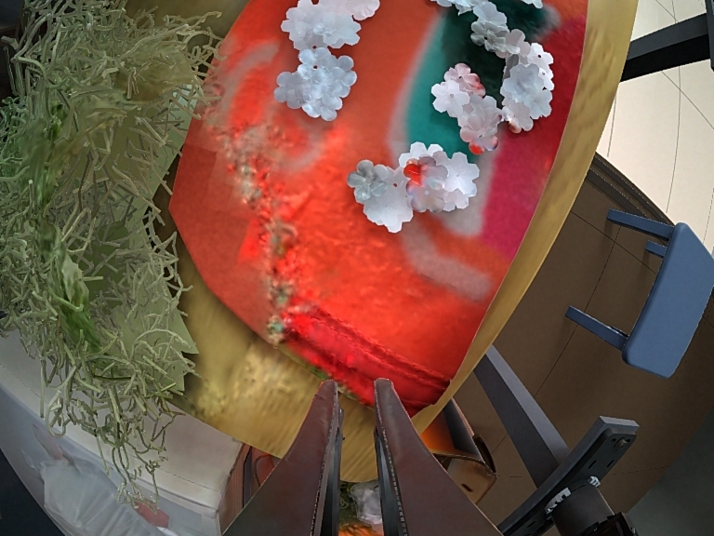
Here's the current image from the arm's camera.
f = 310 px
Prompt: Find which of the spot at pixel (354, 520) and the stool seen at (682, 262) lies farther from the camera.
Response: spot at pixel (354, 520)

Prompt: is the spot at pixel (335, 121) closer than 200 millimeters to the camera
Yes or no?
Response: yes

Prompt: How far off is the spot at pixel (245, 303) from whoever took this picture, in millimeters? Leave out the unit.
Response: 174

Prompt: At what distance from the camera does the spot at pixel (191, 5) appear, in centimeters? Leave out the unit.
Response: 14.4

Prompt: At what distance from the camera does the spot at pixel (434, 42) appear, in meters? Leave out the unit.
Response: 0.143

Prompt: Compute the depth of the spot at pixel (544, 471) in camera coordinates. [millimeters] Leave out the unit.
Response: 276

